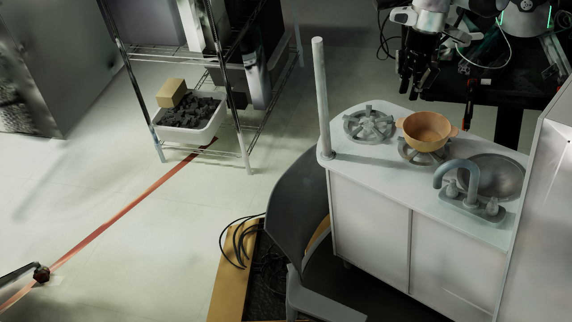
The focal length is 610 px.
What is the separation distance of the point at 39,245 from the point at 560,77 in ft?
7.356

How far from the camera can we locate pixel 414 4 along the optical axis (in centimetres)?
141.4

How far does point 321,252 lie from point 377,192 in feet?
1.632

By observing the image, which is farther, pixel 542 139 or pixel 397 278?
pixel 397 278

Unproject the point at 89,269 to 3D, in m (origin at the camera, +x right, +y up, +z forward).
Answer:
(-0.842, -0.467, 2.616)

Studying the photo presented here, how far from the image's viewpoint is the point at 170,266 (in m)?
2.569

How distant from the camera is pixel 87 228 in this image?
2799 millimetres

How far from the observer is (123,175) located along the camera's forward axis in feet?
9.935

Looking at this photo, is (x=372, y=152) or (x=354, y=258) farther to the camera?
(x=354, y=258)

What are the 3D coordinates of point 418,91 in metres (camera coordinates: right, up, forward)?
(0.325, 0.170, 1.495)

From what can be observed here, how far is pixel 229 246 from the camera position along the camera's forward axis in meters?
2.217

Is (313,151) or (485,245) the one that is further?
(313,151)

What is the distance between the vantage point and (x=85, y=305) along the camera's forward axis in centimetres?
248.3

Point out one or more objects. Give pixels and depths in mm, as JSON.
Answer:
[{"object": "round container", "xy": [422, 125], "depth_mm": 1585}, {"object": "tap spout", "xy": [476, 170], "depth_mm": 1328}, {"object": "tap knob", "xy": [490, 211], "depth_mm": 1372}]

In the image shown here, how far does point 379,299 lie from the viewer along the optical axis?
5.886 feet

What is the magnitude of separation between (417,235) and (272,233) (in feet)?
1.216

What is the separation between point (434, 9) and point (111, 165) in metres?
2.134

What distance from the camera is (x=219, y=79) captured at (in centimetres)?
321.9
